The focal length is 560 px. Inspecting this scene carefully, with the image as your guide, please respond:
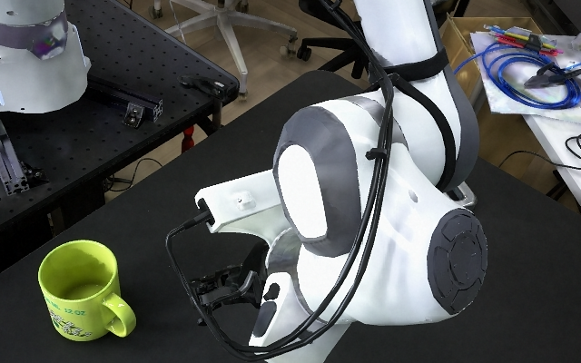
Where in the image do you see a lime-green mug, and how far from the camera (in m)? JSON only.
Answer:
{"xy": [90, 313], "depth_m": 0.637}

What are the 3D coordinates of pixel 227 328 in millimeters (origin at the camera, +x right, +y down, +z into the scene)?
(-82, 191, 721)

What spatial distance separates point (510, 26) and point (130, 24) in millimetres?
1439

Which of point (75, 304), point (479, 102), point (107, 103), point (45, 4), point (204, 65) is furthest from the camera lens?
point (479, 102)

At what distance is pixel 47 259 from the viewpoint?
644mm

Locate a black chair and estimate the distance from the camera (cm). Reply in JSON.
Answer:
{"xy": [363, 60], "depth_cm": 221.4}

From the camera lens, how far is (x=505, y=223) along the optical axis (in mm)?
924

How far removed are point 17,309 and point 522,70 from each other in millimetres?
1150

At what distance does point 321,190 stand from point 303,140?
0.038 meters

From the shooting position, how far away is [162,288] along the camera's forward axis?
0.747 metres

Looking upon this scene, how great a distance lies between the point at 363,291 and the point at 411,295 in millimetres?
39

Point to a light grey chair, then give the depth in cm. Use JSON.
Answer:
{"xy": [210, 15], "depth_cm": 225.6}

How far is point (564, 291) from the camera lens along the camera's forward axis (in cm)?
84.5

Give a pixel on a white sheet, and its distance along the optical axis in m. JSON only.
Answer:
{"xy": [494, 95], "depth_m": 1.229}

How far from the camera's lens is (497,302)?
0.813m

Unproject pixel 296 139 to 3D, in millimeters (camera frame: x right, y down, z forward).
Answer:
(4, -30, 394)

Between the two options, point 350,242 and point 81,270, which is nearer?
point 350,242

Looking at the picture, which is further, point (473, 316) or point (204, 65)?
point (204, 65)

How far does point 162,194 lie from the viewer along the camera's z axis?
85.7 cm

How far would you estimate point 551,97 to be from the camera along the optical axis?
124.1cm

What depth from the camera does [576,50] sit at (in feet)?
4.628
